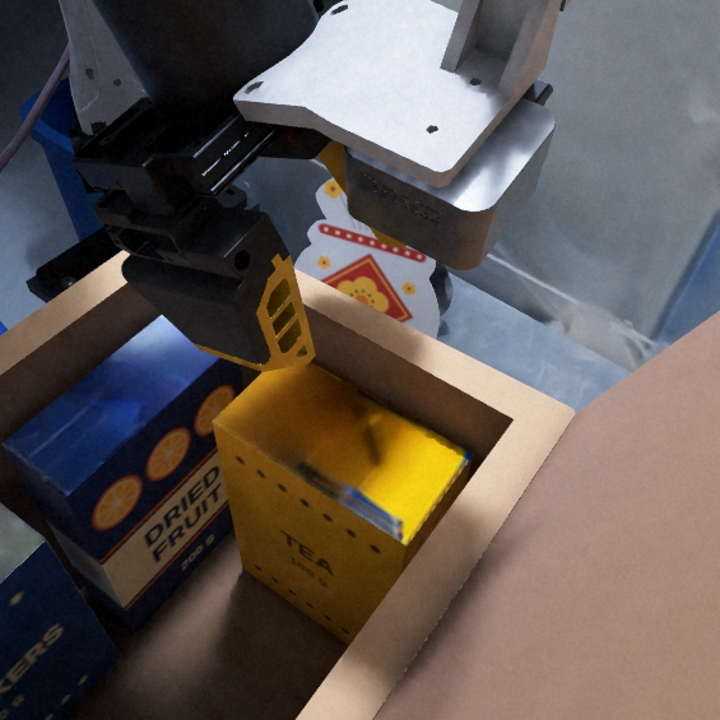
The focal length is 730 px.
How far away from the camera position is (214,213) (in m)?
0.219

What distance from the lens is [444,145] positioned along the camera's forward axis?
0.168 metres

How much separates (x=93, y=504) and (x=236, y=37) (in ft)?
0.725

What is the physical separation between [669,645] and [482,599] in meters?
0.112

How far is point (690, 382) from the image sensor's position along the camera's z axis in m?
0.208

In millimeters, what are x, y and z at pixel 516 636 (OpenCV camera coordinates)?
(38, 67, 176)

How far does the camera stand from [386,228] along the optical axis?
0.626 ft

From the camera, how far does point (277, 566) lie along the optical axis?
415 millimetres

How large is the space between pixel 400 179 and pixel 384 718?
15.8 cm

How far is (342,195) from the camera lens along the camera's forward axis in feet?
1.694

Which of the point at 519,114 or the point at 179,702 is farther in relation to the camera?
the point at 179,702

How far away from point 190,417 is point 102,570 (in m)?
0.091

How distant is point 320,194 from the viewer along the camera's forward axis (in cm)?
52.1

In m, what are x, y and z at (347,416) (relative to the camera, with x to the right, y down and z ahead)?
(-0.006, 0.027, 0.343)

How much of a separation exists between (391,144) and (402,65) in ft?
0.091

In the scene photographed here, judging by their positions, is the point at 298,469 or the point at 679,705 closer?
the point at 679,705

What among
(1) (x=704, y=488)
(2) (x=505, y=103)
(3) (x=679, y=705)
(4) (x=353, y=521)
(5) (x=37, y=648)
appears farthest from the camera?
(5) (x=37, y=648)

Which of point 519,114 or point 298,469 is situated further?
point 298,469

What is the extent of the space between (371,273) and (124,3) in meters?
0.363

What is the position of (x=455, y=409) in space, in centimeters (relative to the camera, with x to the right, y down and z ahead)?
(4.3, 2.2, 32.6)

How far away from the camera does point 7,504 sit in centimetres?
35.3

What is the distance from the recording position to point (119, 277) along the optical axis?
0.353 metres

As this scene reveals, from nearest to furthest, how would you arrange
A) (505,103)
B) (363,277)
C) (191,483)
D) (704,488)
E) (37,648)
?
(704,488), (505,103), (37,648), (191,483), (363,277)
